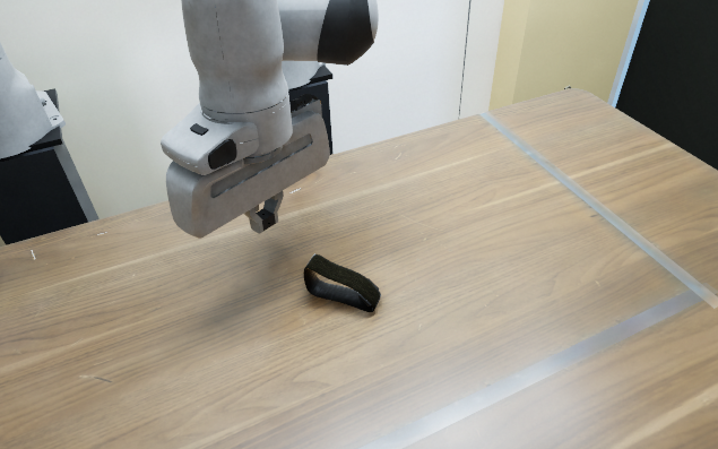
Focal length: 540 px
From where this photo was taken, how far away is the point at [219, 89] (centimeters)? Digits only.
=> 50
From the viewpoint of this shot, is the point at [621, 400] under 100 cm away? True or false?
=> True.
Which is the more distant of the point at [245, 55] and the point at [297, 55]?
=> point at [297, 55]
